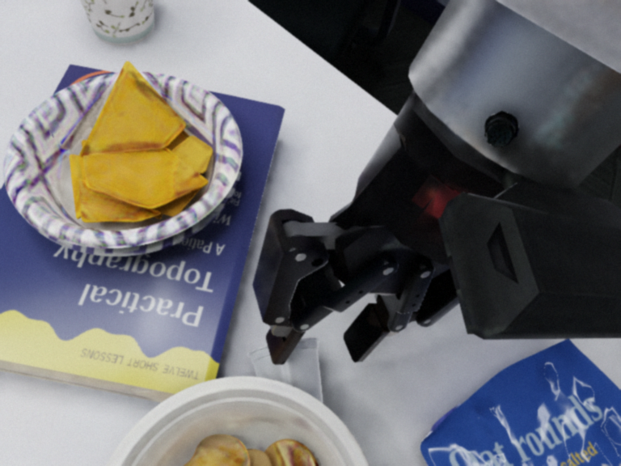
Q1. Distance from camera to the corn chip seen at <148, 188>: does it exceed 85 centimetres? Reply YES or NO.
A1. NO

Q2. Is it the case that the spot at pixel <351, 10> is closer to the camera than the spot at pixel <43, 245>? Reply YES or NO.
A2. NO

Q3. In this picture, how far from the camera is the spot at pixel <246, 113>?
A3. 42.4 centimetres

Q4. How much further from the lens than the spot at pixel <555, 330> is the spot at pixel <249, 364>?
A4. 21.7 centimetres

